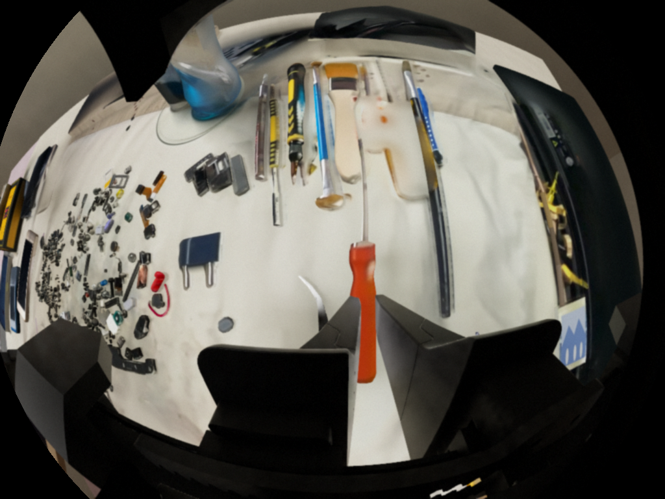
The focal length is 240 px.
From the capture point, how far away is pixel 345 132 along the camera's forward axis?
0.573 feet

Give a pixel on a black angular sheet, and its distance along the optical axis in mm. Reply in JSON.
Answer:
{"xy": [405, 29], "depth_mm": 176}

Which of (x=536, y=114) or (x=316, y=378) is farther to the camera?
(x=536, y=114)

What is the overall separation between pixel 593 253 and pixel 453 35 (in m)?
0.30

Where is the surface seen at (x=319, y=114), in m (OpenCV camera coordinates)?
(-0.011, -0.114, 0.181)

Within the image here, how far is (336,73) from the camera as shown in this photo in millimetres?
191

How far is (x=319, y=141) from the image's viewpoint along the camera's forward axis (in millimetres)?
175

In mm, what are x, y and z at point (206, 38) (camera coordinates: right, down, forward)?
(-98, -164, 115)

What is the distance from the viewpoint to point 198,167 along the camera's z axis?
0.582 ft

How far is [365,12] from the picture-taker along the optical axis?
183mm

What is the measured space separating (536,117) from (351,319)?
0.33 metres

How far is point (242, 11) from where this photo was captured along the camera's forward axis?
307mm

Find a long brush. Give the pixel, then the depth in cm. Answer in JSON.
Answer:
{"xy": [430, 169], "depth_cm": 16.7}

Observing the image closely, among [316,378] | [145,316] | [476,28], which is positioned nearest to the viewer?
[316,378]

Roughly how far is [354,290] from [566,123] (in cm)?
39.3

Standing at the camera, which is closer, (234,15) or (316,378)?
(316,378)

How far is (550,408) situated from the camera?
2.1 cm

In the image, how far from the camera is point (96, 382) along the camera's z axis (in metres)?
0.02

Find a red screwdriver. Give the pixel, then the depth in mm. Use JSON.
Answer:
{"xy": [364, 269], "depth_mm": 106}

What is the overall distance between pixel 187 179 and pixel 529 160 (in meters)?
0.34
